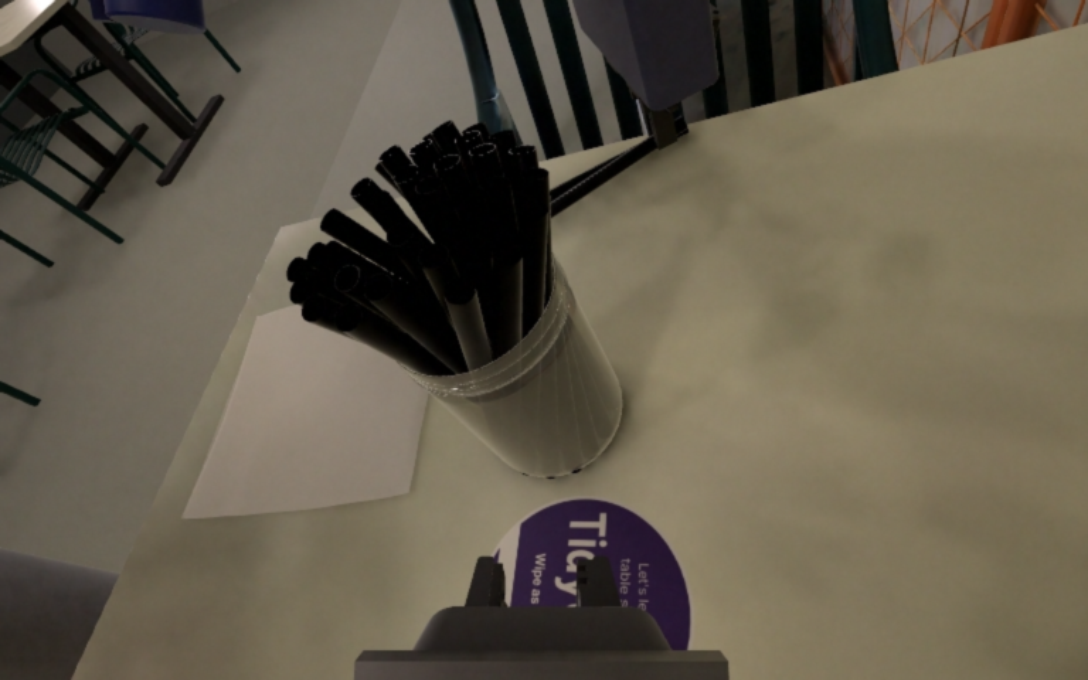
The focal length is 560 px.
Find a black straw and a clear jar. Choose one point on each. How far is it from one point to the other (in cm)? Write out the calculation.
Black straw: at (468, 326), depth ≈ 21.2 cm
Clear jar: at (546, 420), depth ≈ 29.2 cm
Gap in the image plane ≈ 5.5 cm
Depth gap = 29.2 − 21.2 = 8.0 cm
Distance = √(gap in the image plane² + depth gap²) = √(5.5² + 8.0²) = 9.7 cm
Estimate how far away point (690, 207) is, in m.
0.439
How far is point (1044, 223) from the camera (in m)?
0.333
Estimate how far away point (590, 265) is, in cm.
44.3
